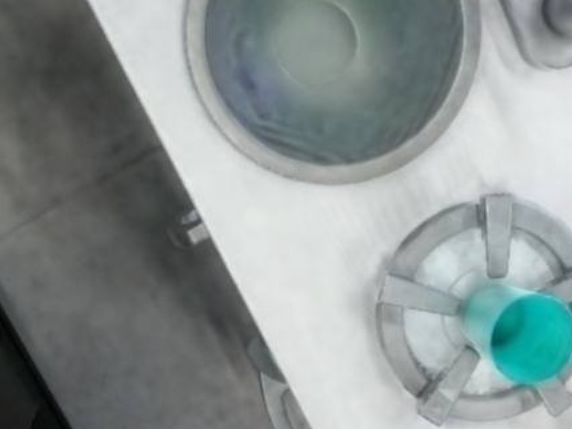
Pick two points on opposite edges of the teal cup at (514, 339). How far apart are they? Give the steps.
Actual span ≈ 4.7 cm
Endpoints: (506, 376), (527, 290)
Apparent span = √((527 - 506)² + (376 - 290)²) = 89 px
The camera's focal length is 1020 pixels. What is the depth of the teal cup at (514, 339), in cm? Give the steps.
Distance from the camera = focal length × actual span / apparent span = 1020 × 4.7 / 89 = 53.9 cm
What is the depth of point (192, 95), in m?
0.56
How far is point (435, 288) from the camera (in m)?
0.58
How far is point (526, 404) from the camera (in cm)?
61.1
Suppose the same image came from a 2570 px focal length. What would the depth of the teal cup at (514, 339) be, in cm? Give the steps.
Distance from the camera = focal length × actual span / apparent span = 2570 × 4.7 / 89 = 135.7 cm
